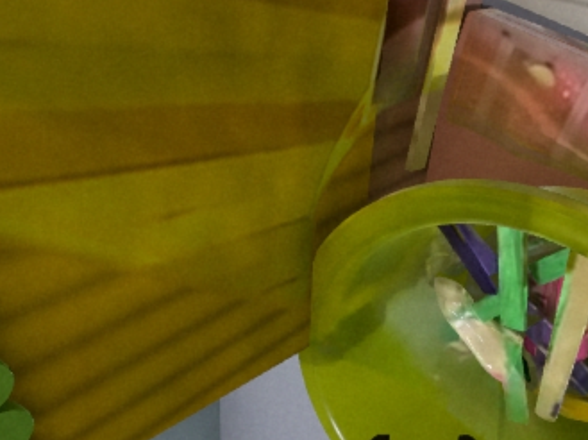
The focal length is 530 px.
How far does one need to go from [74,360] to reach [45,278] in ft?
0.057

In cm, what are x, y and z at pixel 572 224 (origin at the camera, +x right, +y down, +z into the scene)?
(5.2, 0.0, 9.0)

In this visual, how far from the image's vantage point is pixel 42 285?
9.2 centimetres

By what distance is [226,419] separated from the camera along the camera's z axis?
0.420m

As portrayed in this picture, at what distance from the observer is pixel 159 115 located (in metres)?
0.097

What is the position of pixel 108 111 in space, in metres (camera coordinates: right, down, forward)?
(-0.025, -0.014, 0.090)

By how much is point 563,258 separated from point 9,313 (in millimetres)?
133

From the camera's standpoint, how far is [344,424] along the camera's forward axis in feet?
0.542

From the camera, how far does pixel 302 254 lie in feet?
0.454

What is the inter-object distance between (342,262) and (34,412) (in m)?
0.071

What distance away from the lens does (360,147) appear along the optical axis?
0.140 metres

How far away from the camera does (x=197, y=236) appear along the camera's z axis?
11.1 cm

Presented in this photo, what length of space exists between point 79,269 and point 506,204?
0.075 meters

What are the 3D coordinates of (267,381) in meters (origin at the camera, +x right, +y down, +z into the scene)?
(-0.016, 0.112, 0.361)

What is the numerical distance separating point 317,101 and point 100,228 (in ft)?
0.170

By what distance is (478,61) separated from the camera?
0.564ft

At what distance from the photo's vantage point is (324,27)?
0.116 m
